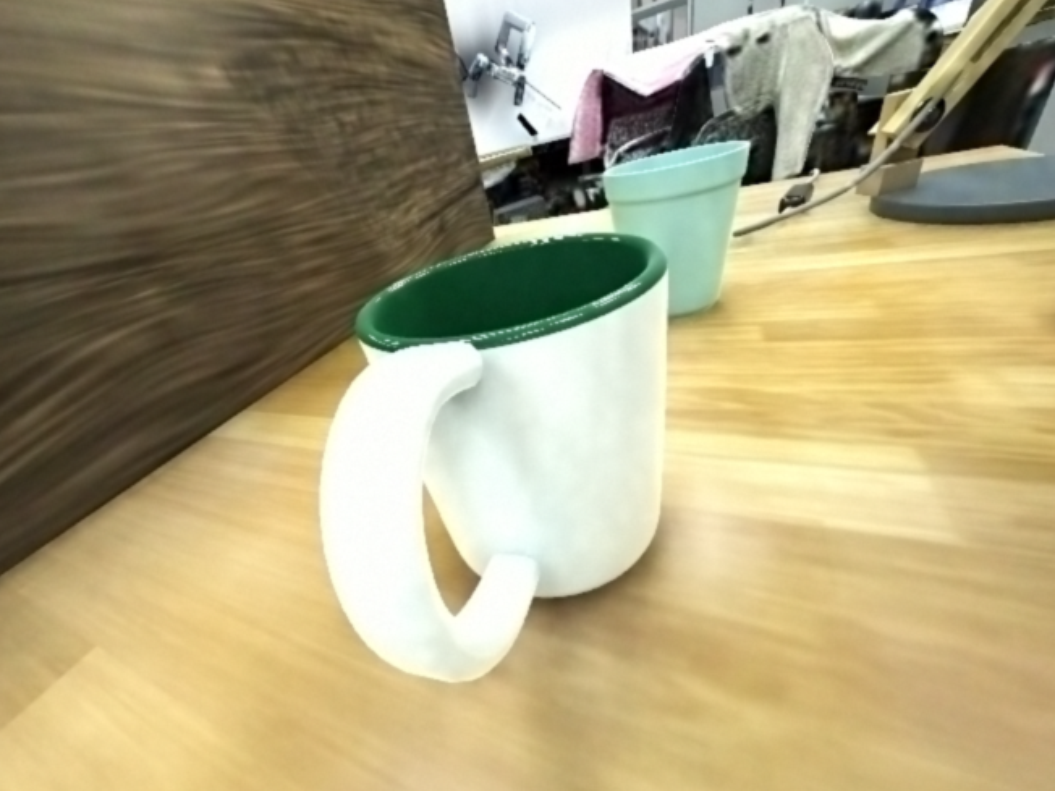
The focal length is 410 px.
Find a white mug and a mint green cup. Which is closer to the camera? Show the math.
White mug: at (526, 374), depth: about 7.2 cm
Mint green cup: at (696, 225), depth: about 21.6 cm
Compare the depths: 7.2 < 21.6
Closer: white mug
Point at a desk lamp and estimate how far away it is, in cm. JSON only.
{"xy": [1013, 193], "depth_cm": 26.8}
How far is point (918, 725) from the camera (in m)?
0.081
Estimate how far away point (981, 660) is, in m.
0.087
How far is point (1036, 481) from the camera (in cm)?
11.8
